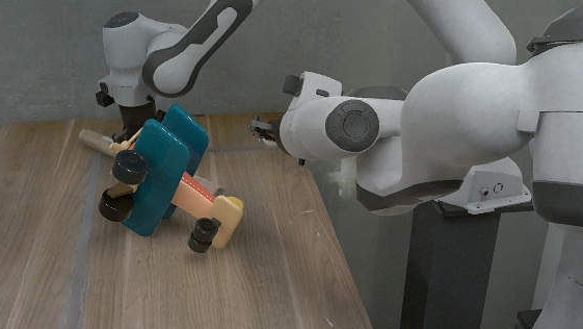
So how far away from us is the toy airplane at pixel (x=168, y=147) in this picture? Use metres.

About 1.23 meters.

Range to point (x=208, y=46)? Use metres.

About 1.33 meters.

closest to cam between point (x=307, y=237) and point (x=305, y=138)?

Point (x=305, y=138).

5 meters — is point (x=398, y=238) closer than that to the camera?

Yes.

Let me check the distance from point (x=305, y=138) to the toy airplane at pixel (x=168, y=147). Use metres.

About 0.33 meters.

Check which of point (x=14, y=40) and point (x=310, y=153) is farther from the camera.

Point (x=14, y=40).

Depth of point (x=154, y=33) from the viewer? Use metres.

About 1.40 meters.

